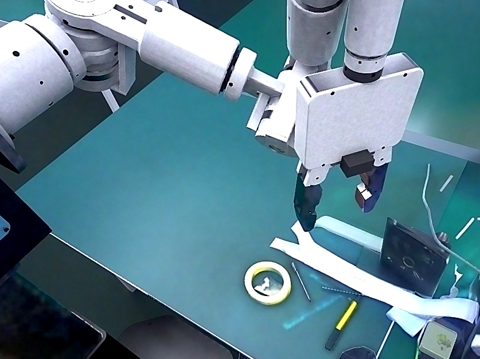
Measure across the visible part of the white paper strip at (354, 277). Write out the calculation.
Real span: about 42.8 cm
Edges: (273, 241), (440, 317)
Apparent span = sqrt((440 - 273)^2 + (317 - 241)^2) = 183 px
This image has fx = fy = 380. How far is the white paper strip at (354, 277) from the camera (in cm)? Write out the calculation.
Depth = focal length * real span / apparent span = 380 * 42.8 / 183 = 88.9 cm
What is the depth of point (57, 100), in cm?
58.3
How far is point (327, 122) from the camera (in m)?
0.468
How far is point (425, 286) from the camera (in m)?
0.810
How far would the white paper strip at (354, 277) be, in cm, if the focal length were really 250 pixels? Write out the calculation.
Depth = focal length * real span / apparent span = 250 * 42.8 / 183 = 58.5 cm
